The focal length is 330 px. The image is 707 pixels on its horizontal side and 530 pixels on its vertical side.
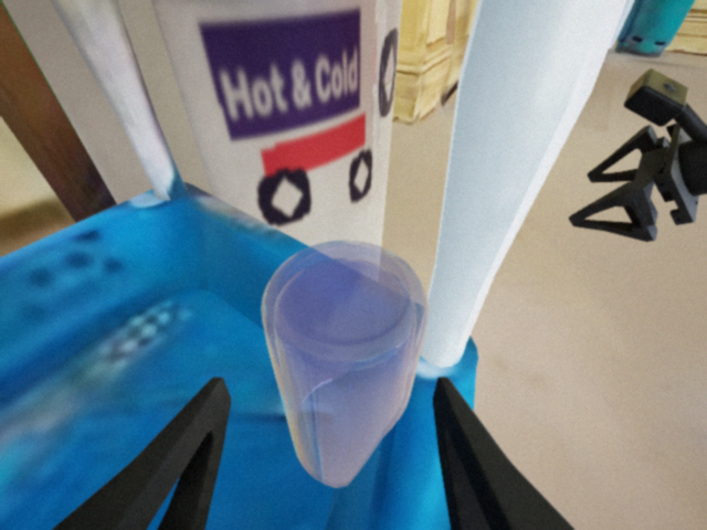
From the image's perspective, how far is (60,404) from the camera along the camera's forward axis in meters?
0.224

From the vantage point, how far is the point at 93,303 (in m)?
0.257

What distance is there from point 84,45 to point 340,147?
21.4 centimetres

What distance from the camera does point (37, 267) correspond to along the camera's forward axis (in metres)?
0.225

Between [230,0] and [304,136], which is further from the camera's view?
[304,136]

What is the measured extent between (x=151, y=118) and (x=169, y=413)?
0.206 metres

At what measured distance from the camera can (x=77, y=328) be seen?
25.3 centimetres

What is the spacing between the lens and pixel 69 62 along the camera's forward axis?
334 millimetres

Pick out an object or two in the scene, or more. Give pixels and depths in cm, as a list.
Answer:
- transparent glass [345, 358]: 10.3 cm

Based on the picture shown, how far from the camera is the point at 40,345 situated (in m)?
0.237

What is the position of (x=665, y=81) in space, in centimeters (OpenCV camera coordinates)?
(29.1, -17.2, 31.1)

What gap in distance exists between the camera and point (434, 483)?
0.135 m

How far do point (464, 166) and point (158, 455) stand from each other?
107mm

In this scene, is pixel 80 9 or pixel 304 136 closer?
pixel 80 9

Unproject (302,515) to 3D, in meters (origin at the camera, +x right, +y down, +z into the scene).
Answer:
(-0.028, 0.138, 0.183)

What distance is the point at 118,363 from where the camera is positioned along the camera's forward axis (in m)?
0.246

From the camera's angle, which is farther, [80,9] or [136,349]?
[136,349]

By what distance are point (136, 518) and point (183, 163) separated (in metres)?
0.313
